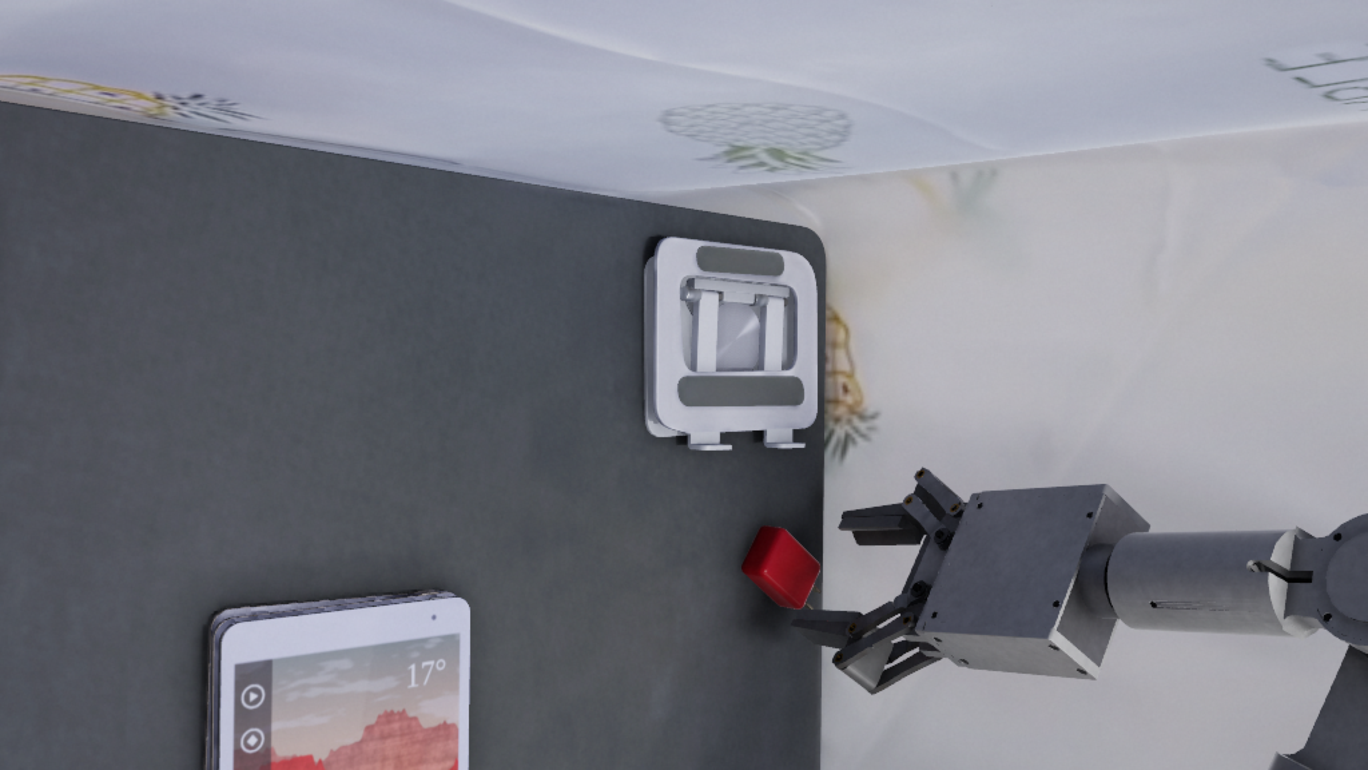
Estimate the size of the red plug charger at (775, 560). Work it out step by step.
Real size ≈ 5.1 cm
Endpoints: (753, 540), (809, 592)
Size in the image = √((809 - 753)² + (592 - 540)²) = 76 px
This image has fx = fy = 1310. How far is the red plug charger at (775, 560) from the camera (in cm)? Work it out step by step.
Depth = focal length · real size / size in the image = 1310 · 5.1 / 76 = 87.9 cm
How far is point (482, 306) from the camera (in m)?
0.703
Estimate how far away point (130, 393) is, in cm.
57.7
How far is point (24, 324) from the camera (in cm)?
54.7
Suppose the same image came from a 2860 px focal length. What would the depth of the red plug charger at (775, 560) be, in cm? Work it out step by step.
Depth = focal length · real size / size in the image = 2860 · 5.1 / 76 = 191.9 cm
